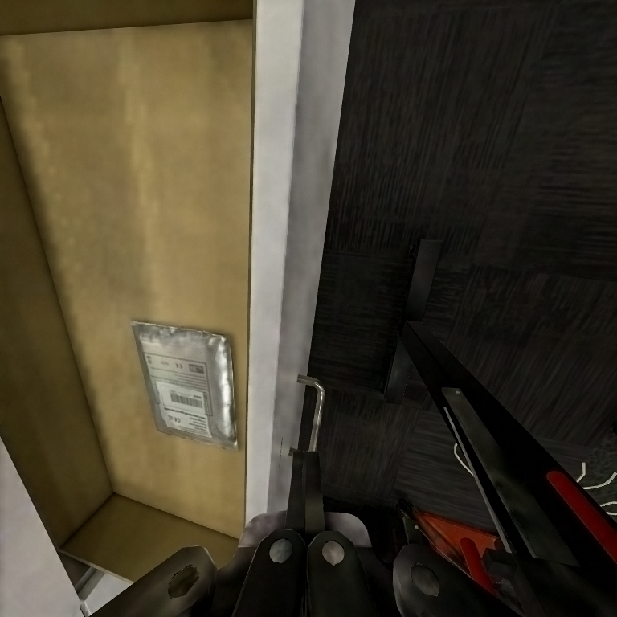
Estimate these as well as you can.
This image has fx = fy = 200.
the silver packet near [190, 398] z distance from camera ... 26.5 centimeters
pixel [516, 410] z distance from camera ... 76.9 centimeters
pixel [149, 390] z distance from camera ... 28.3 centimeters
pixel [175, 380] z distance from camera ... 26.2 centimeters
pixel [529, 255] z distance from camera ... 61.9 centimeters
